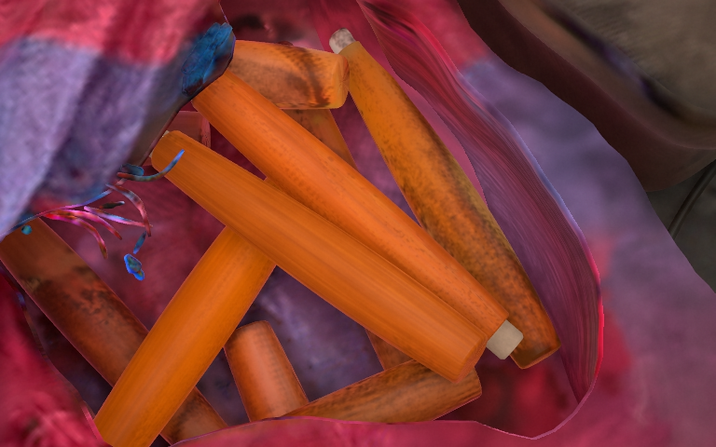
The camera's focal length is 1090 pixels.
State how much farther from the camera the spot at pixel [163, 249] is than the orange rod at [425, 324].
8.7 cm
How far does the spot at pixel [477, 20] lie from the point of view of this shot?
51.3 cm
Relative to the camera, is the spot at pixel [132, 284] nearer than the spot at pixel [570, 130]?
No
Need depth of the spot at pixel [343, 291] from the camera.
43.5 cm
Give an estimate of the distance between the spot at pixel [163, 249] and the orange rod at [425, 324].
14.9 cm
